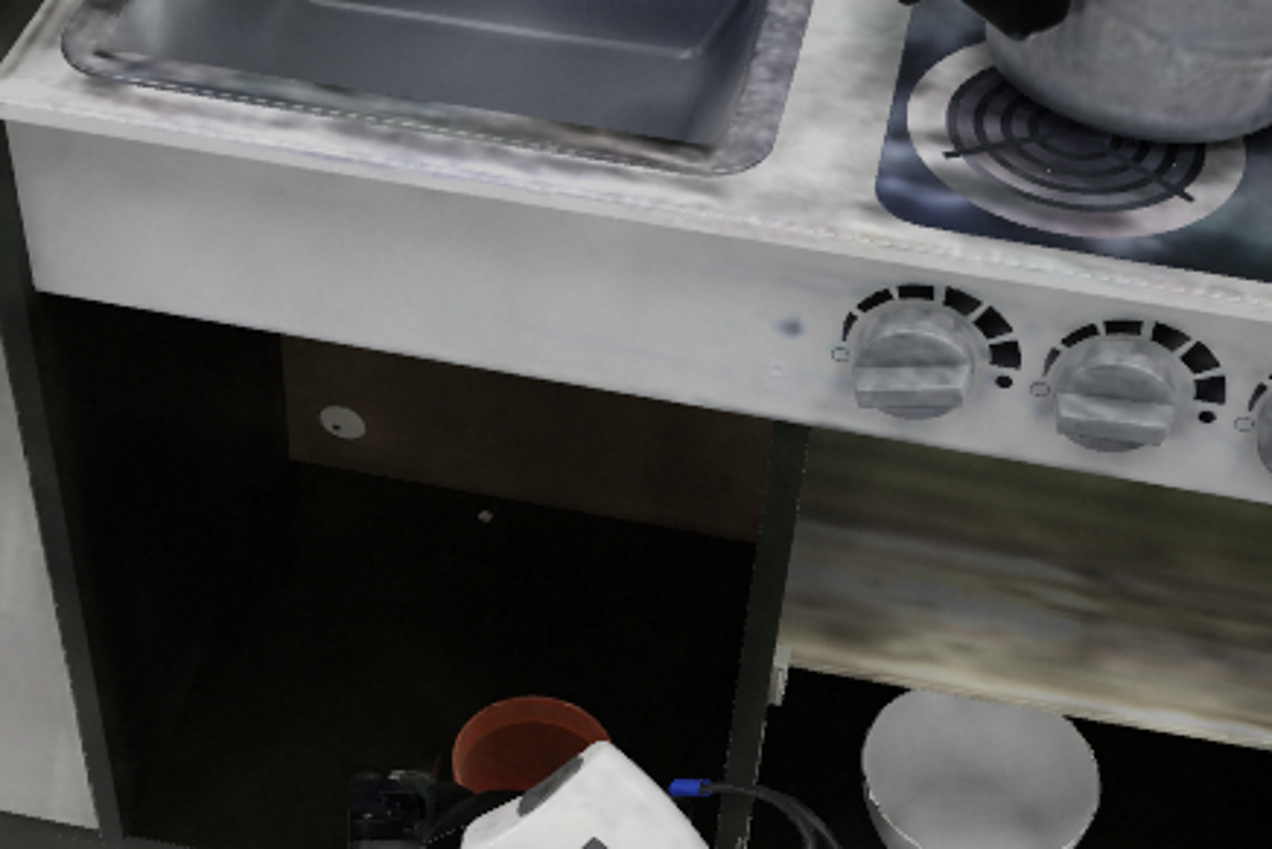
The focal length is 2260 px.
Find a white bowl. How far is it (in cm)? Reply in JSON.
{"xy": [1040, 783], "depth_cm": 113.6}
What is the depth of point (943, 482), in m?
1.05
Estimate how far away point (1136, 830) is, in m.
1.14
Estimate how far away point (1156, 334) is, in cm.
76.7
